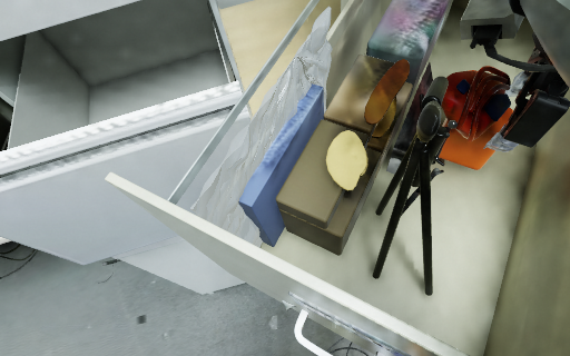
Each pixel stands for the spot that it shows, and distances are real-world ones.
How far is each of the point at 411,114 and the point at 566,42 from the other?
371 mm

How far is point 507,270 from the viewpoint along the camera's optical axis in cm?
41.6

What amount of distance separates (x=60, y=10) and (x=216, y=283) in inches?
41.36

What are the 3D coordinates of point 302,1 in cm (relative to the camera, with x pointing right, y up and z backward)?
(5.0, 51.3, -95.3)

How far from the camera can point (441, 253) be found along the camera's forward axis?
1.451 feet

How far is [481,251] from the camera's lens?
437 mm

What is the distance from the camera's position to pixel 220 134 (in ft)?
0.947

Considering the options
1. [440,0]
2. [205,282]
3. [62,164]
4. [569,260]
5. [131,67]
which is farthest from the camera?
[205,282]

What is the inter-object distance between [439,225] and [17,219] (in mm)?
567

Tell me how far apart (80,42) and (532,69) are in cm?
80.8

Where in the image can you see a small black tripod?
[424,152]

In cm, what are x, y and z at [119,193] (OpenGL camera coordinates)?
(-22.2, -2.0, -44.1)

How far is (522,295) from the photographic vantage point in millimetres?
352

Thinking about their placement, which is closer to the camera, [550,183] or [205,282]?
[550,183]

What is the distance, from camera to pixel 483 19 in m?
0.255

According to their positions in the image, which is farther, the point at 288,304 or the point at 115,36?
the point at 115,36

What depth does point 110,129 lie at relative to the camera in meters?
0.347

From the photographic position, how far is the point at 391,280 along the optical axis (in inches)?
17.08
